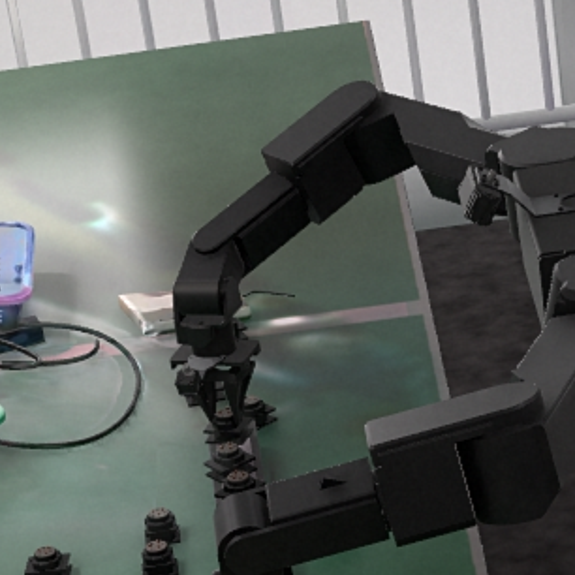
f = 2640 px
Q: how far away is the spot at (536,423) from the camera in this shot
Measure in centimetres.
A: 238
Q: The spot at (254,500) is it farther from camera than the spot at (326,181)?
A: No
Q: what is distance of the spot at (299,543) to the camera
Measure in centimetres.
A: 241
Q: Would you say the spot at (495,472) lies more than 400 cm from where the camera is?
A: No
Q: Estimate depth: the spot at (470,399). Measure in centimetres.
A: 244
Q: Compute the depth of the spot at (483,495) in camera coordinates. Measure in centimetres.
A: 240
